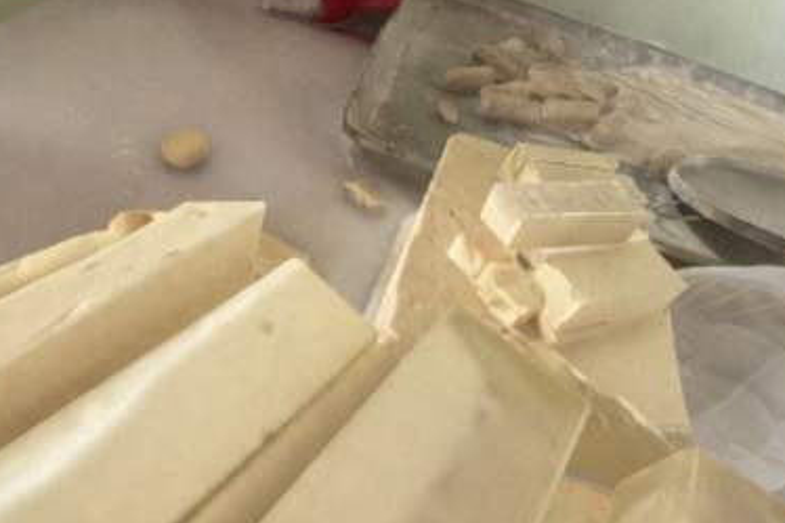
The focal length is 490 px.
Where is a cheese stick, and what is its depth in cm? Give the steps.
Pixel: (569, 221)
Endpoints: (481, 216), (646, 213)
Size in pixels = √((646 − 481)² + (216 − 213)²) = 165 px
Real size ≈ 5.4 cm
Distance = focal length × real size ÷ size in pixels = 490 × 5.4 ÷ 165 = 16.0 cm
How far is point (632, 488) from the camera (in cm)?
4.8
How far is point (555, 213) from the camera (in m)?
0.151
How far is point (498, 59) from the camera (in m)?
0.482
